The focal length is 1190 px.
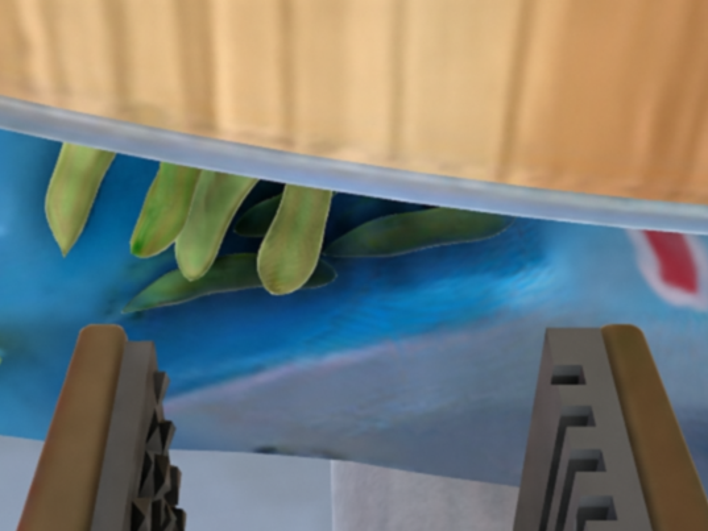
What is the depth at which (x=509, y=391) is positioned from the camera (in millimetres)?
304

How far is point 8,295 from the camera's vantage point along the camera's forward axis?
27.9 centimetres

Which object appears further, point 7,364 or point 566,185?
point 7,364

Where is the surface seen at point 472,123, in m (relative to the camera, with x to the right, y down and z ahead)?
(0.015, -0.018, 0.150)

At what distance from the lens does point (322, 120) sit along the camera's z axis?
14.9 cm

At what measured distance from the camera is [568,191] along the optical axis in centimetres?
15.7

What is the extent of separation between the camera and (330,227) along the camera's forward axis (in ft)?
0.947

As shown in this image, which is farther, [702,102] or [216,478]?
[216,478]

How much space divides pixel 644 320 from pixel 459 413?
0.171 feet

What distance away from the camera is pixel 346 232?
0.290m

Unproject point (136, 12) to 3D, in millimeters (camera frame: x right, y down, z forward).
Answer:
(-25, -29, 139)

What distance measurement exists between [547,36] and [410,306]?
15.8cm

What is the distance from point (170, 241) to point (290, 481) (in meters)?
1.083

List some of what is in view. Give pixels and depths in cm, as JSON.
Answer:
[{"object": "bean pods", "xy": [431, 225], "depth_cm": 28.3}, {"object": "bean pod", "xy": [162, 210], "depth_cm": 25.4}]

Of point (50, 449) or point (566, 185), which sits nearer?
point (50, 449)

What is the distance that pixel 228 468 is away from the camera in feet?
4.252

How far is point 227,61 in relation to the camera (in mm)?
143

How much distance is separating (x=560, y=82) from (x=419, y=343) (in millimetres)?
158
